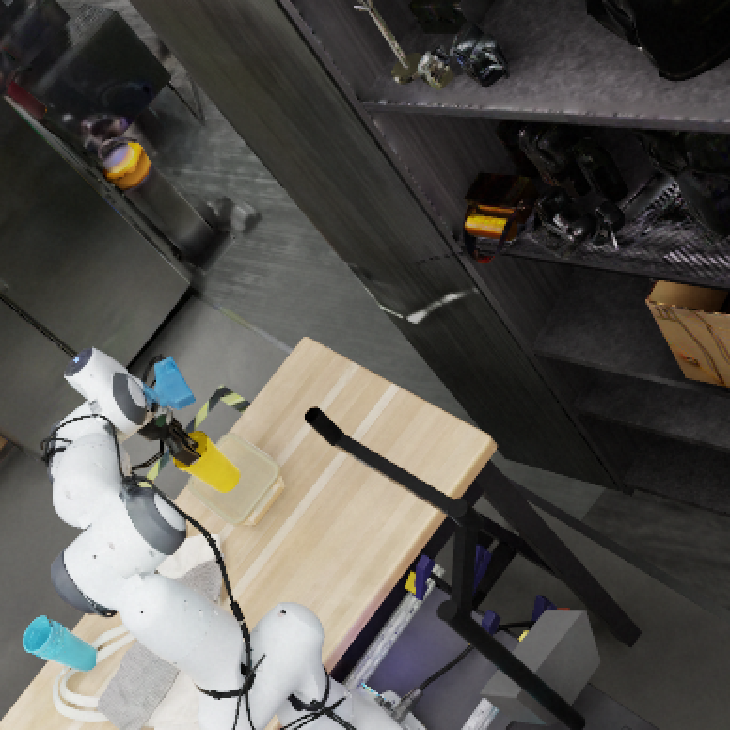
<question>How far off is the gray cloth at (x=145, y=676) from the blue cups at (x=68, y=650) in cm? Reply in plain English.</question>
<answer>Around 18 centimeters, point to point.</answer>
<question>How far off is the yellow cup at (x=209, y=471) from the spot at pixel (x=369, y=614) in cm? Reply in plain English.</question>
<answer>Around 43 centimeters, point to point.</answer>
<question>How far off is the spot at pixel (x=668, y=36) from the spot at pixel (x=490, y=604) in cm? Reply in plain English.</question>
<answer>Around 185 centimeters, point to point.</answer>
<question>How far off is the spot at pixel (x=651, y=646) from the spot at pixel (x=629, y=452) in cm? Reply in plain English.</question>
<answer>Around 51 centimeters, point to point.</answer>
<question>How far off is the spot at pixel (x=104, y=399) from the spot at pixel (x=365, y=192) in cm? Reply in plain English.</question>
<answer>Around 70 centimeters, point to point.</answer>
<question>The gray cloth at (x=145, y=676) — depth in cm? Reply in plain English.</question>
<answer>About 219 centimeters.</answer>
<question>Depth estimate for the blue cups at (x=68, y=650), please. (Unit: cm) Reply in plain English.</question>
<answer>Somewhere near 224 centimeters.</answer>
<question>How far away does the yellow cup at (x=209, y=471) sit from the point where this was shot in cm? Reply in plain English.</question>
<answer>That's 221 centimeters.</answer>
